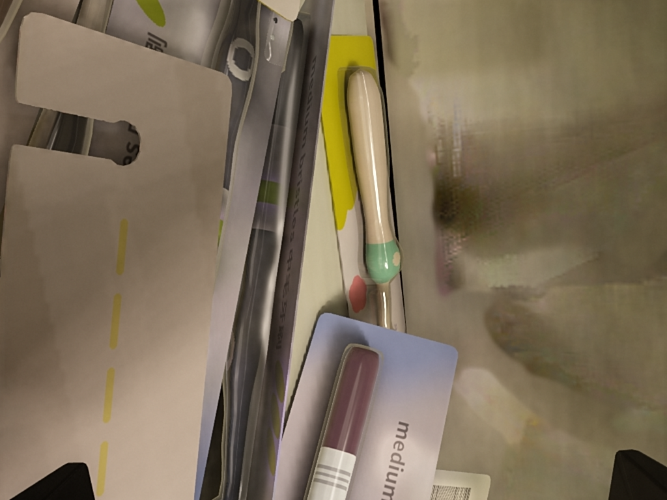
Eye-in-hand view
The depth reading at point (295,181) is 218 mm.
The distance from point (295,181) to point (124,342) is 79 mm.
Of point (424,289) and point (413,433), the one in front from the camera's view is point (413,433).
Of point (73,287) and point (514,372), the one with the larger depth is point (514,372).
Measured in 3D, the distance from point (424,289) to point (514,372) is 55 mm.
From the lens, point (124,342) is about 159 mm away.
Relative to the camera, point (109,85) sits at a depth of 149 mm.
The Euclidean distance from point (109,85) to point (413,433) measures 168 mm.
